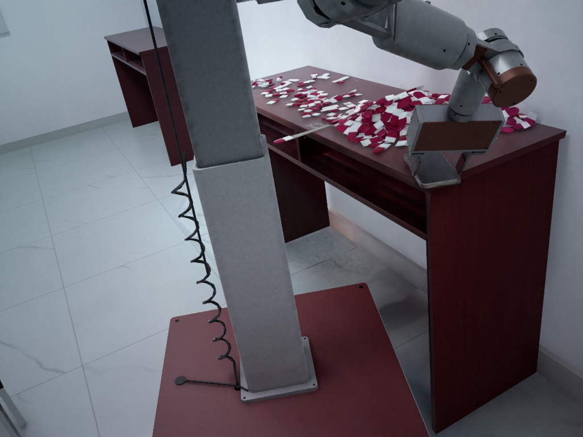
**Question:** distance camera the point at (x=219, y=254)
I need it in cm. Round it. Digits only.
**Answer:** 103

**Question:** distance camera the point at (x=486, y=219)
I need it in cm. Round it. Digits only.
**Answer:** 120

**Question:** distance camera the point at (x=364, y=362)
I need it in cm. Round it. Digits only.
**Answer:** 126

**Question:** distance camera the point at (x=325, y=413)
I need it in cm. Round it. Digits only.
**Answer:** 114

